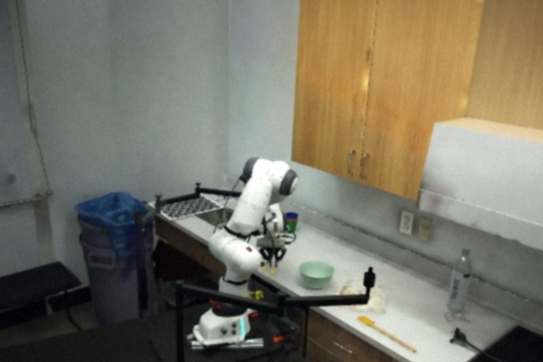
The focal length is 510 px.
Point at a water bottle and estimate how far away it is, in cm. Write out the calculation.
Pixel: (456, 293)
Opposite edges: (454, 312), (464, 255)
Apparent size = sqrt((464 - 454)^2 + (312 - 255)^2) = 58 px
Actual size: about 26.0 cm
Distance = focal length * actual size / apparent size = 510 * 26.0 / 58 = 228.6 cm
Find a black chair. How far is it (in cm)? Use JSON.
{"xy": [65, 280], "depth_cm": 319.7}
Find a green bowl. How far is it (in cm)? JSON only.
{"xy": [307, 269], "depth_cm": 241.6}
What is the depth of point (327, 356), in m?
2.256
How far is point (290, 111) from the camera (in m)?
3.035
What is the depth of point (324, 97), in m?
2.328
